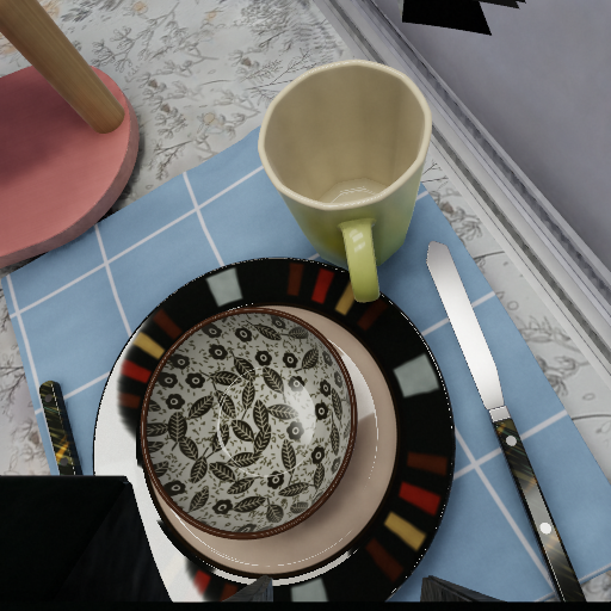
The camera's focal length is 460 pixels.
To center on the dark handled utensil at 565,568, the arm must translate right.
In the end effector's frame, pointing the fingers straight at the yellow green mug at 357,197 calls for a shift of 2.6cm right and 7.9cm up.
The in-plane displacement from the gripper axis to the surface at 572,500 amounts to 13.6cm right and 7.4cm down.
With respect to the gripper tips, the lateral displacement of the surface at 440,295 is 7.7cm right.
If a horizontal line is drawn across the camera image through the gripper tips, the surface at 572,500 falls above it.
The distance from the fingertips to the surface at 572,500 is 18.9cm.
